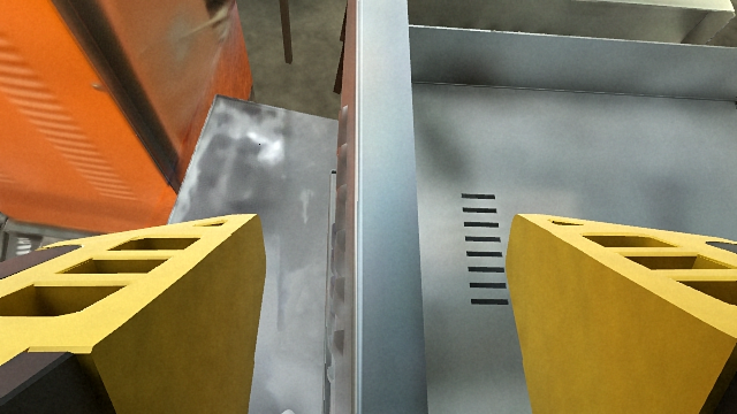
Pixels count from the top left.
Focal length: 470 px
What's the distance between the spot at (485, 104) and the spot at (375, 8)? Give it in centimeters. A rough figure will do.
12 cm
Which is at a greater distance from the camera, the spot at (35, 197) or the spot at (464, 307)?
the spot at (35, 197)
Estimate the distance between the camera and the spot at (375, 8). Give it in centimeters. A rough figure will do.
11 cm
i need the depth for the spot at (411, 117)
Give it in centimeters. A rough figure will do.
10 cm
Need depth of the spot at (154, 290) from the camera. Give it in centimeters. A rough figure will do.
5 cm
